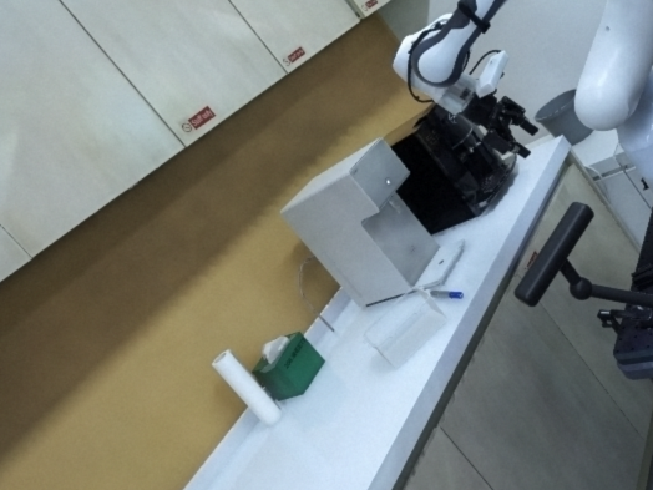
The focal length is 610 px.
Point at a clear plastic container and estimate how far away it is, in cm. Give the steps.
Position in the image: (416, 317)
Edges: (378, 351), (432, 299)
Size in pixels = √((432 − 378)² + (351 − 299)²) = 75 px
Actual size ≈ 16.5 cm
Depth = focal length × actual size / size in pixels = 610 × 16.5 / 75 = 134.2 cm
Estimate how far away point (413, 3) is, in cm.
245.9
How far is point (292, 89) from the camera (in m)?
2.106
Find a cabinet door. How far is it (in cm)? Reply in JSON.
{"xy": [49, 139], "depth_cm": 121.6}
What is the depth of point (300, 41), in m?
1.760
